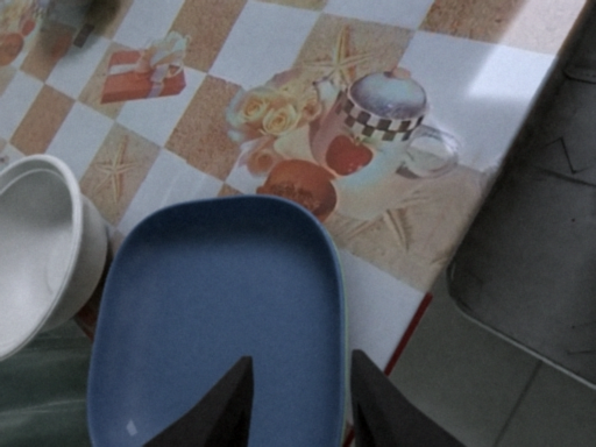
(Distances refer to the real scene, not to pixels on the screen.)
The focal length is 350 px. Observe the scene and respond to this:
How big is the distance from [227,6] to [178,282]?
21.1 cm

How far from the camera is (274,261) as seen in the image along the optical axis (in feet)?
0.61

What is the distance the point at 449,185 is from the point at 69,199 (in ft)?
0.89

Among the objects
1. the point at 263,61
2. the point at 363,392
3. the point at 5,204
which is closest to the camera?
the point at 363,392

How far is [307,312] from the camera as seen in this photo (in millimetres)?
172

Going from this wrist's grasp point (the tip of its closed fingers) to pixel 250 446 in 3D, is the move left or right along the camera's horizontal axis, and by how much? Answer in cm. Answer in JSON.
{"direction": "left", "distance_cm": 2.4}

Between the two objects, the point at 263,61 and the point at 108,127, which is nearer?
the point at 263,61

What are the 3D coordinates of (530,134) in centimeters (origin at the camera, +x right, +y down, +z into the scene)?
(27.6, -10.6, 41.6)

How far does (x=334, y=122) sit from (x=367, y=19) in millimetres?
69

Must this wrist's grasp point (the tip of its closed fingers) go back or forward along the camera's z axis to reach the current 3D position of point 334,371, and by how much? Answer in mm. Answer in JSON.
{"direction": "forward", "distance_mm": 44}

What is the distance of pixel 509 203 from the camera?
0.41m

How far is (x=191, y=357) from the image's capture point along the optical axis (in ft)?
0.63

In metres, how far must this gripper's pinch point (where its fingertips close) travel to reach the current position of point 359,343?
0.07

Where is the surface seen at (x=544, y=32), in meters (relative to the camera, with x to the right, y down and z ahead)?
(0.119, -0.092, 0.168)

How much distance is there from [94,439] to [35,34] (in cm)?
43.0

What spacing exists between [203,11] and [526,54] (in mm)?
234

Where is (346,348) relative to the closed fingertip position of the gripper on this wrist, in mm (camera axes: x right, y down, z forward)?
(19, 6, 34)

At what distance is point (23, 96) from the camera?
36.6 cm

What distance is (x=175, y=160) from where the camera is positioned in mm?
250

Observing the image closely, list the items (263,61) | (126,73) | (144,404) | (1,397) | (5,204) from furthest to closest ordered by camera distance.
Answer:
(1,397), (126,73), (5,204), (263,61), (144,404)

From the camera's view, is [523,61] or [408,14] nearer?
[523,61]

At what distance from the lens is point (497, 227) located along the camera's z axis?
0.40 m

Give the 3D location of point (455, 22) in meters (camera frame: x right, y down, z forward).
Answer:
(0.085, -0.108, 0.188)

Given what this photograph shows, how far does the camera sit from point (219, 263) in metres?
0.20

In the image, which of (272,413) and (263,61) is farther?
(263,61)

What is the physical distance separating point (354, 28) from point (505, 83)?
0.312 feet

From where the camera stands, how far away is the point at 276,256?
0.19 metres
